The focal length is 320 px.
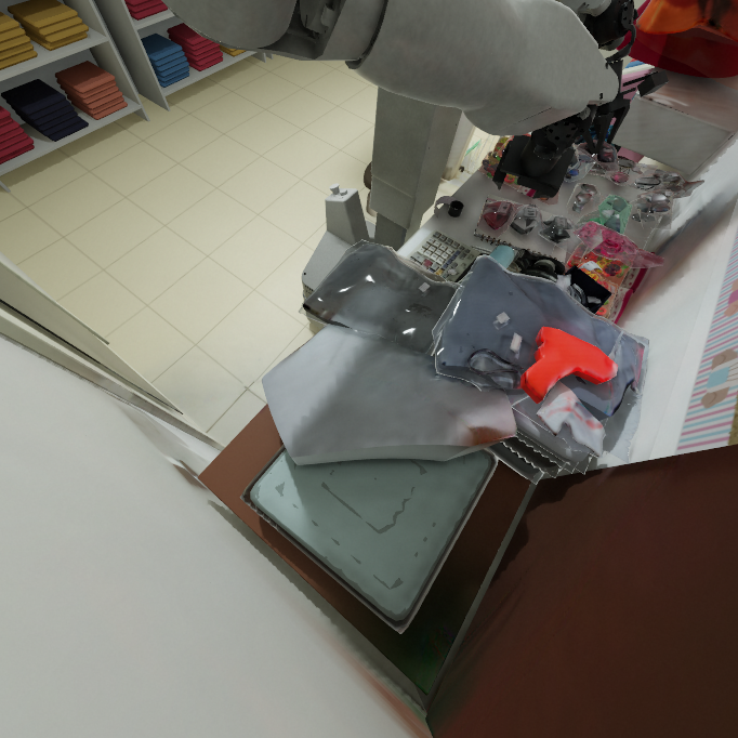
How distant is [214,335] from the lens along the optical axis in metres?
1.630

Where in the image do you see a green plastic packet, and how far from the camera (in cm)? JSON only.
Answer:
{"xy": [613, 219], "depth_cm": 75.3}

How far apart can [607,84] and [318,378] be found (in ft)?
1.662

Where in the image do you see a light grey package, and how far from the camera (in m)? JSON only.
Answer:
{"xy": [374, 398], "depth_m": 0.425}

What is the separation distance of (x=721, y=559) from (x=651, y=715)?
10.8cm

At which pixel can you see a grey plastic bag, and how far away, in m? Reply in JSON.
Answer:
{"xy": [363, 277], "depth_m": 0.554}

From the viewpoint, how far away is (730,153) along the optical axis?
74.2 cm

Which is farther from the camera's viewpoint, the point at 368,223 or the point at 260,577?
the point at 368,223

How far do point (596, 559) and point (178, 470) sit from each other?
589 millimetres

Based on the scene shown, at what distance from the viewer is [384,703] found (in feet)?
1.162

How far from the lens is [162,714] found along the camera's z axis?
149 mm

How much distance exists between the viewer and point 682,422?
1.172 feet

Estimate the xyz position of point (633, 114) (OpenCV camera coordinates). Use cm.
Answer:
(69.9, -68.0, 86.6)

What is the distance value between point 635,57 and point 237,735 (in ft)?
4.835

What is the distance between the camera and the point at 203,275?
177.7 centimetres

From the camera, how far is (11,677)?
0.116 meters

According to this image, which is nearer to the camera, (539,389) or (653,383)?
(539,389)

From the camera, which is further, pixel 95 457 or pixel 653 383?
pixel 653 383

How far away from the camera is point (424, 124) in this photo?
2.433 feet

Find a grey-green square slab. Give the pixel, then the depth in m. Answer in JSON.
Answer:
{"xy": [359, 523], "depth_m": 0.433}

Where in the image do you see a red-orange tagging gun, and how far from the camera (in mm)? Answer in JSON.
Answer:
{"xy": [595, 366], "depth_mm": 417}

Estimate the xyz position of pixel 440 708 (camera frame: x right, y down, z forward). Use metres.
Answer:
(0.083, 0.398, 0.393)
